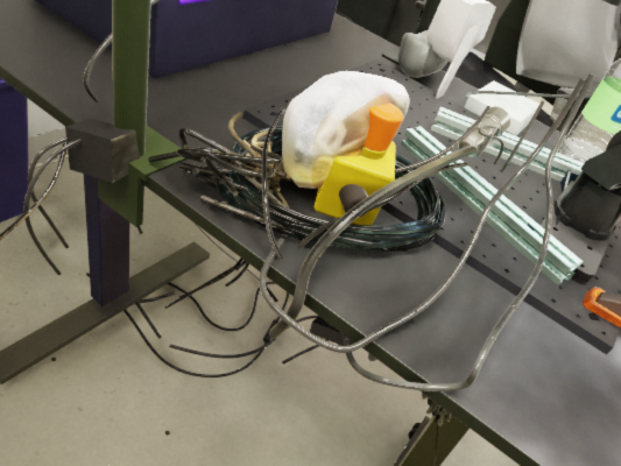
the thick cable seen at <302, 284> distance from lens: 44.4 cm
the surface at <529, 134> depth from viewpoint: 81.3 cm
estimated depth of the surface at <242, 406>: 132.0 cm
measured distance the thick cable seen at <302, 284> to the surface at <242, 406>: 96.6 cm
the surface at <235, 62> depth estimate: 74.9 cm
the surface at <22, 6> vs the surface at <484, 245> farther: the surface at <22, 6>
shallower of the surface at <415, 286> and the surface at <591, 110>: the surface at <415, 286>
